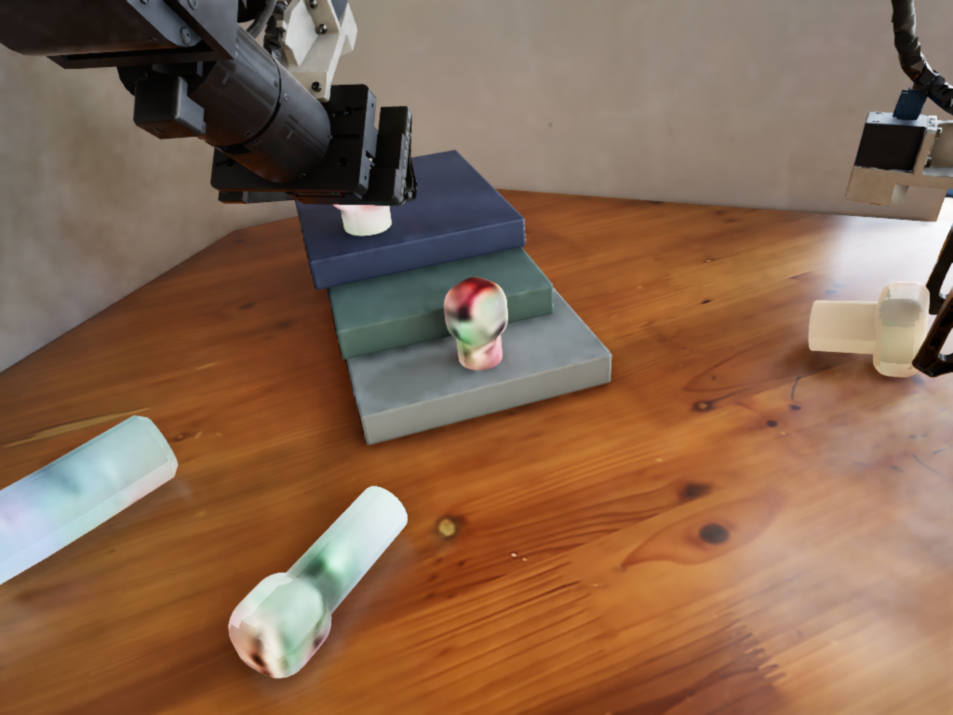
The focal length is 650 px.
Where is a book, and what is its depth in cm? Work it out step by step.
Location: (394, 379)
Edges: (353, 395), (593, 332)
Size in pixels = sqrt((593 - 353)^2 + (395 - 332)^2) = 248 px
True size ≈ 17.1 cm
Distance from the camera = focal length * true size / size in pixels = 650 * 17.1 / 248 = 44.8 cm
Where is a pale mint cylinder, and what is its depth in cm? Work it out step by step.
Location: (280, 619)
Edges: (244, 661), (402, 504)
Size in pixels = sqrt((402 - 244)^2 + (661 - 504)^2) = 223 px
True size ≈ 10.2 cm
Distance from the camera = focal length * true size / size in pixels = 650 * 10.2 / 223 = 29.7 cm
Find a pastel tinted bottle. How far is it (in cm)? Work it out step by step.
Location: (112, 480)
Edges: (54, 461), (92, 528)
Size in pixels = sqrt((92 - 54)^2 + (528 - 461)^2) = 77 px
True size ≈ 4.3 cm
Distance from the camera = focal length * true size / size in pixels = 650 * 4.3 / 77 = 36.3 cm
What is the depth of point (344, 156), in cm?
38.3
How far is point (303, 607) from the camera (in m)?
0.285
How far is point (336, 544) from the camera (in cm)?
31.4
